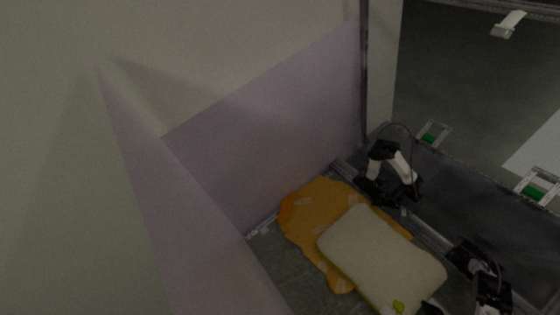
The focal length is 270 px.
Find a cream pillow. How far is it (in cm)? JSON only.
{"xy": [379, 255], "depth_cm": 126.6}
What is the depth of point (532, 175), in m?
1.373
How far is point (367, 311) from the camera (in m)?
1.227
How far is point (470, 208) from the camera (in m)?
1.398
